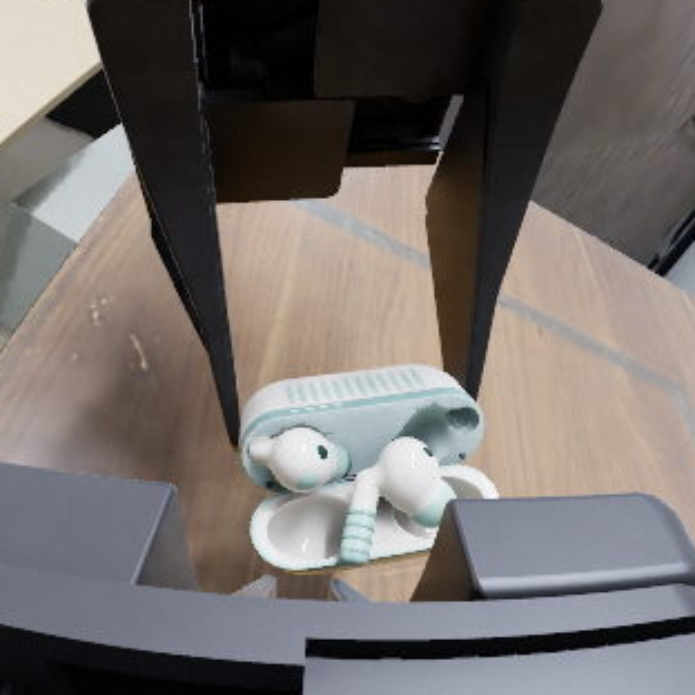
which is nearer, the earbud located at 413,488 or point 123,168 the earbud located at 413,488
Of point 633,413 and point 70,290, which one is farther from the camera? point 633,413
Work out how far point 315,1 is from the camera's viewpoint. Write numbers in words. one hundred fifty-five millimetres
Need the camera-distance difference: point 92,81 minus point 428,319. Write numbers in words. one thousand three hundred twelve millimetres
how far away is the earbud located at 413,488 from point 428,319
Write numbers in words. two hundred seventy-six millimetres
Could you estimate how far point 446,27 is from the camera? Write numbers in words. one hundred forty-four millimetres
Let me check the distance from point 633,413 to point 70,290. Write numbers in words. three hundred eighty-seven millimetres
